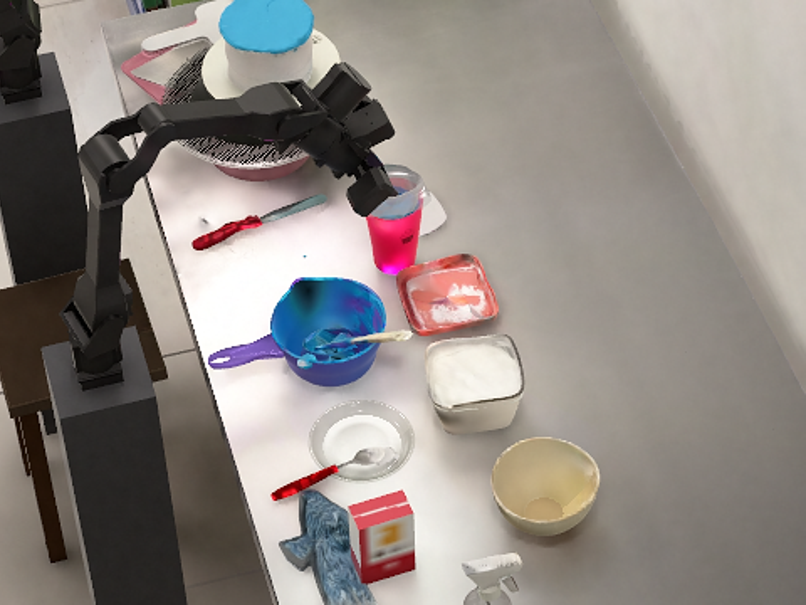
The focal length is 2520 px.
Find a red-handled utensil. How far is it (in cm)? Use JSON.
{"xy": [361, 457], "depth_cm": 343.8}
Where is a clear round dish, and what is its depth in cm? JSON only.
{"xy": [383, 429], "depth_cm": 348.9}
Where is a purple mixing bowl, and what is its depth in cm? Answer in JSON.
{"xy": [309, 316], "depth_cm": 360.7}
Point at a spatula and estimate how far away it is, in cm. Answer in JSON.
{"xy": [346, 341], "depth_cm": 351.9}
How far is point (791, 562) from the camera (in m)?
3.297
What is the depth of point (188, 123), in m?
3.321
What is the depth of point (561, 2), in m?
4.062
